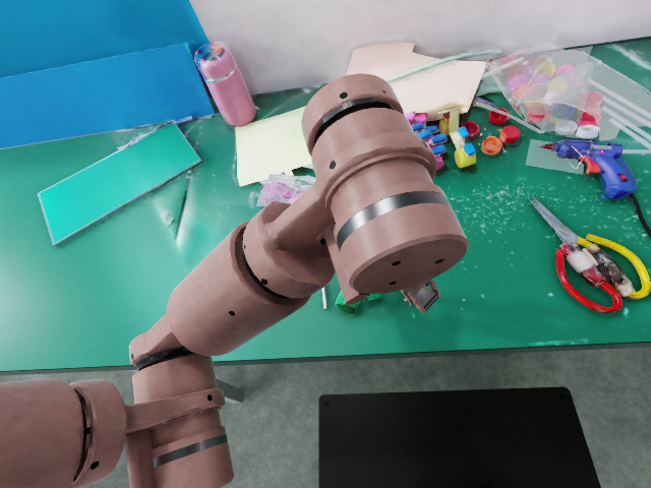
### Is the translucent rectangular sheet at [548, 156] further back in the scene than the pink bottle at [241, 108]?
no

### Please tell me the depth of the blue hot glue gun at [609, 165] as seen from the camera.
about 57.4 centimeters

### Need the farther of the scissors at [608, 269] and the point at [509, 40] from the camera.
the point at [509, 40]

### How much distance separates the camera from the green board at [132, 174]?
about 75.5 centimeters

